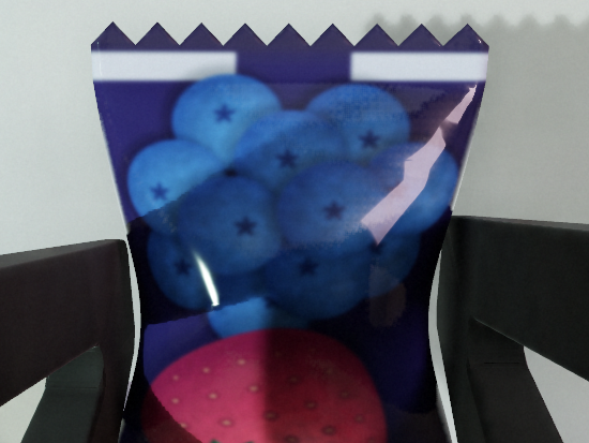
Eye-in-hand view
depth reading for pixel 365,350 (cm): 7.7
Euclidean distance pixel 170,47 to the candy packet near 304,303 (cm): 3.0
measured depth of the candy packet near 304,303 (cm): 7.4
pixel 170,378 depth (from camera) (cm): 7.8
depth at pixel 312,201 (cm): 7.4
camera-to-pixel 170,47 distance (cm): 7.6
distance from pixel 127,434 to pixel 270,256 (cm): 2.8
